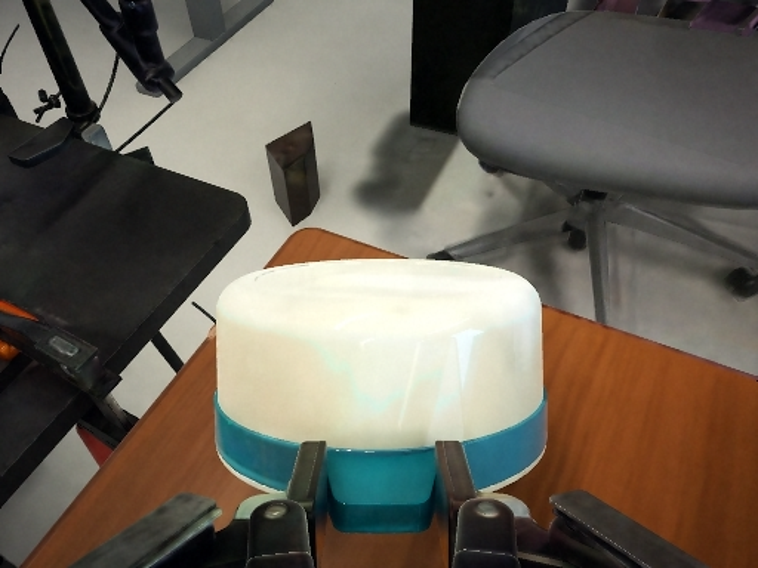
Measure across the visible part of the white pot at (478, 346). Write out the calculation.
Physical span ≈ 11.2 cm
Opposite edges: (215, 396), (546, 396)
Span in the image = 546 - 215 = 331 px
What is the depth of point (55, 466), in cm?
109.2
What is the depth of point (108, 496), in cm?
28.0
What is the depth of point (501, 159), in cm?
89.3
